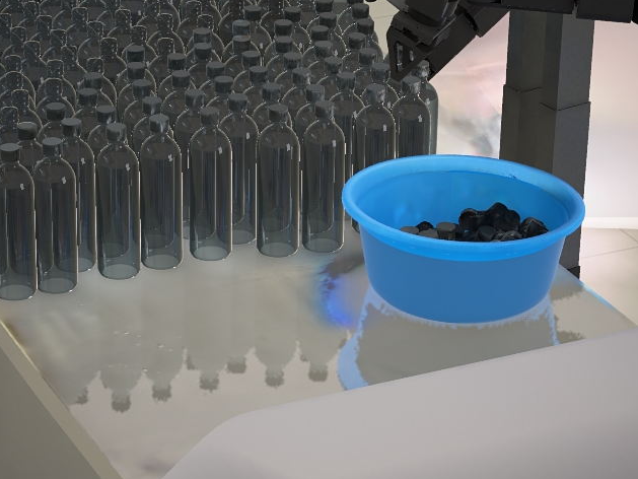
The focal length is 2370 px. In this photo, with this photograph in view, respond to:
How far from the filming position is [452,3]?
10.915ft

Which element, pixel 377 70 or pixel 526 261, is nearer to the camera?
pixel 526 261

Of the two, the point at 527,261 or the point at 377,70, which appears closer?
the point at 527,261

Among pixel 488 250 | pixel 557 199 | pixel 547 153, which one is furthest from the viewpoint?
pixel 547 153

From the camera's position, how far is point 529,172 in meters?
3.439

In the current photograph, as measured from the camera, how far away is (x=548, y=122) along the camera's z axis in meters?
3.943

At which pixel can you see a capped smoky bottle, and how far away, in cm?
(217, 227), 341.9 cm

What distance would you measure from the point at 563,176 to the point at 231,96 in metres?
0.785

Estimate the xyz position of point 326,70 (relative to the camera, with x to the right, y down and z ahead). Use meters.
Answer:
(0.011, -0.253, 3.557)

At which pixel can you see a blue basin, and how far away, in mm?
(416,280), 3247 mm

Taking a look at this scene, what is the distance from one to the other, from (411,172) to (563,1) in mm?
355

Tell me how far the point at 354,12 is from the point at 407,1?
1.448 feet

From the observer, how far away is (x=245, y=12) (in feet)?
12.285

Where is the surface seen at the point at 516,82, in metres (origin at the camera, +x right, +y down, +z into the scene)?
(0.333, -0.264, 3.992)

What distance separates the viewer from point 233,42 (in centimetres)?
362.6

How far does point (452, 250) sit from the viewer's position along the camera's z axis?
3.176 meters

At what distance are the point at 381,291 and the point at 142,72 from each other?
0.514 meters

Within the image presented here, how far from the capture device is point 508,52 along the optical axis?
13.094 feet

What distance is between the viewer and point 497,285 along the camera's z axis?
3.238m
